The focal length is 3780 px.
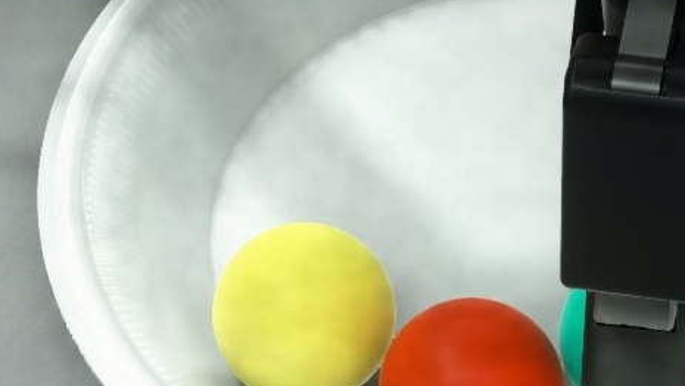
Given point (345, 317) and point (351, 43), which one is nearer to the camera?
point (345, 317)

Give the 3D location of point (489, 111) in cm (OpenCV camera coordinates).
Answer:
(3.5, -1.9, 88.7)

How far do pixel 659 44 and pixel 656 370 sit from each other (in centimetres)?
9.6

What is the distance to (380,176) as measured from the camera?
875 millimetres

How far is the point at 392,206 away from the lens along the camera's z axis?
86.9cm

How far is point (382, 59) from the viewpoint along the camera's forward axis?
89.9 centimetres

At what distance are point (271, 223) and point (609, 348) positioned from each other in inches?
4.45

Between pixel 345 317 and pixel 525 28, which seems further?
pixel 525 28

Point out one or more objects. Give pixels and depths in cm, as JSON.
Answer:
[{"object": "yellow ball", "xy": [293, 332], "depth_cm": 80.1}]

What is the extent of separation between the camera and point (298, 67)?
2.944ft

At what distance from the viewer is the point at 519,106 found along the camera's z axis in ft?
2.911

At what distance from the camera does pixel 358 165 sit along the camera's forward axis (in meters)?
0.877

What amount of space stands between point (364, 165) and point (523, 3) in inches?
2.49

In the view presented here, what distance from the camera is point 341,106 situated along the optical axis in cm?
89.0

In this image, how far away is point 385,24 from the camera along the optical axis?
906mm

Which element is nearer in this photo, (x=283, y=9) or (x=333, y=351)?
(x=333, y=351)

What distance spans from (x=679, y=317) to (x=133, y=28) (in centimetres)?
16.8

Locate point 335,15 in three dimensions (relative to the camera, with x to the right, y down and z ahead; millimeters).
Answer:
(-2, -42, 903)
